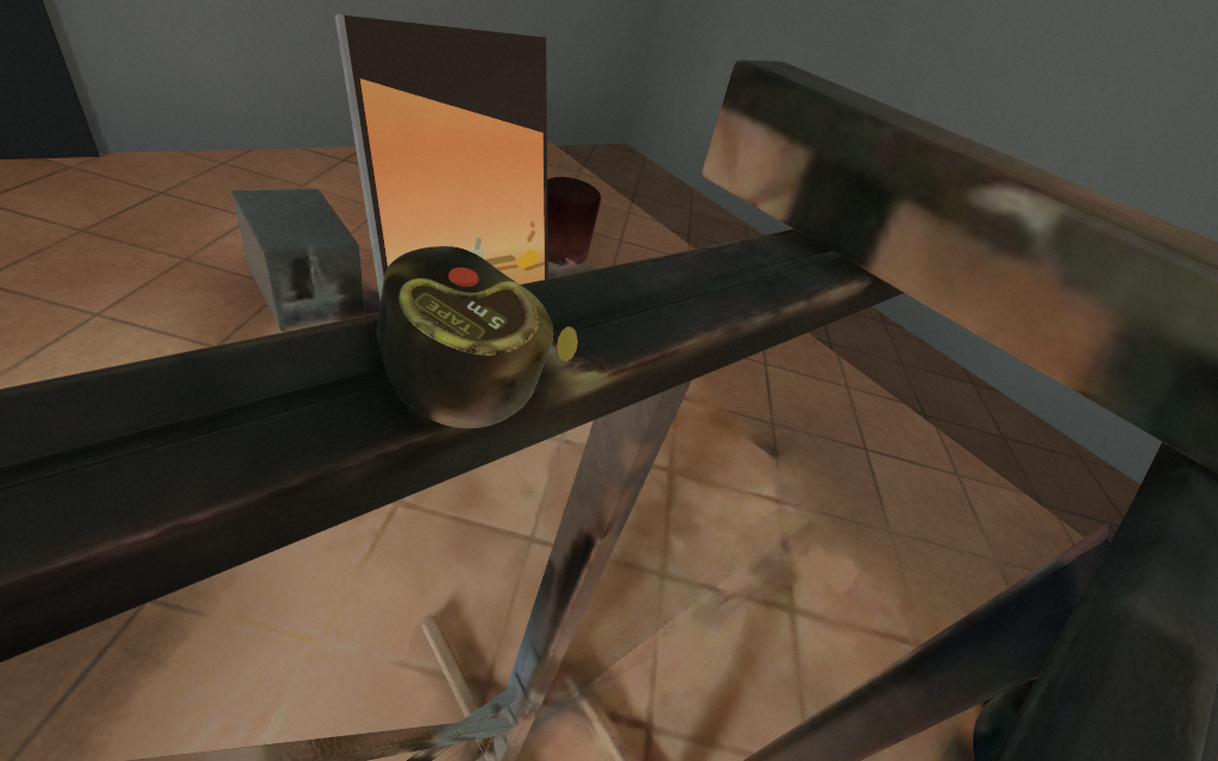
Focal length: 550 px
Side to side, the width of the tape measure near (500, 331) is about 2.4 inches.
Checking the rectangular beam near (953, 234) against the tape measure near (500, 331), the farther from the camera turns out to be the rectangular beam.
